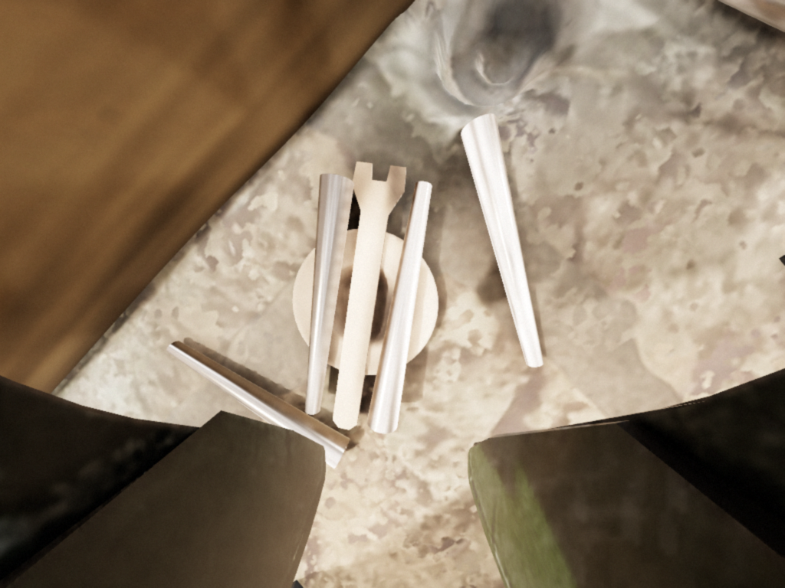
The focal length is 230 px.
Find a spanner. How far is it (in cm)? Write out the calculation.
Pixel: (373, 204)
Endpoints: (356, 424), (379, 180)
Size in pixels = sqrt((379 - 356)^2 + (424 - 180)^2) = 245 px
Real size: about 16.7 cm
Depth = focal length * real size / size in pixels = 230 * 16.7 / 245 = 15.7 cm
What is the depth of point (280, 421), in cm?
17.0
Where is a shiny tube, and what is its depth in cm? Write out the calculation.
Pixel: (393, 378)
Endpoints: (380, 433), (418, 181)
Size in pixels = sqrt((418 - 380)^2 + (433 - 181)^2) = 255 px
Real size: about 15.7 cm
Depth = focal length * real size / size in pixels = 230 * 15.7 / 255 = 14.2 cm
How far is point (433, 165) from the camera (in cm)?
15.7
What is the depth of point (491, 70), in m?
0.189
